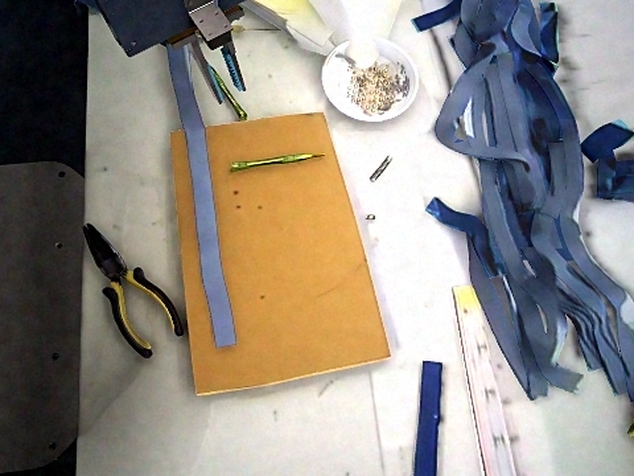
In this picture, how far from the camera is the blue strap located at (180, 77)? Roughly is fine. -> 61 centimetres, roughly.
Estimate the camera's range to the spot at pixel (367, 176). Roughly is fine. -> About 60 centimetres.
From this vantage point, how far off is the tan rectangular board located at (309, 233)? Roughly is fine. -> That's 55 centimetres.
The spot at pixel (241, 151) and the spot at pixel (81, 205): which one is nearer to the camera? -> The closer one is the spot at pixel (241, 151).
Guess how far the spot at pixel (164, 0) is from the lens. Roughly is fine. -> The camera is 47 centimetres from the spot at pixel (164, 0).
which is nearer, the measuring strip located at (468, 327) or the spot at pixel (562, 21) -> That would be the measuring strip located at (468, 327).
